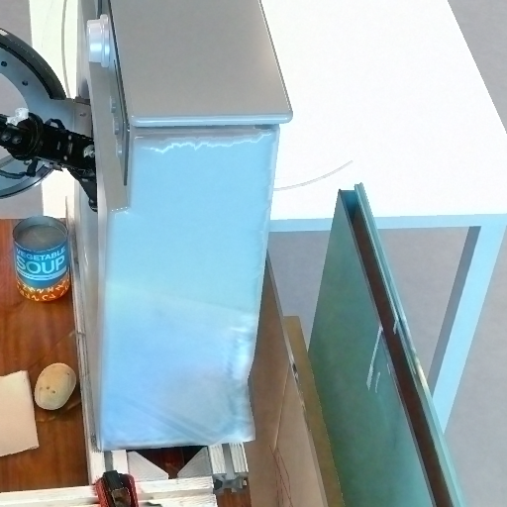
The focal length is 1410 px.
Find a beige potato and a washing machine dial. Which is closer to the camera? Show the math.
Beige potato: at (51, 380), depth ≈ 156.1 cm
Washing machine dial: at (94, 51), depth ≈ 133.8 cm
Comparison: 133.8 < 156.1
Closer: washing machine dial
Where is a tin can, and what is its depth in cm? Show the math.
Pixel: (42, 281)
Opposite edges: (15, 271), (69, 267)
Size in pixels = √((69 − 15)² + (271 − 267)²) = 54 px
Actual size ≈ 6.3 cm
Distance from the camera = focal length × actual size ÷ size in pixels = 1410 × 6.3 ÷ 54 = 164.5 cm
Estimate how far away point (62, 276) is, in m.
1.684
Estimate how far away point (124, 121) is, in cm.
122.4
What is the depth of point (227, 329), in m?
1.376
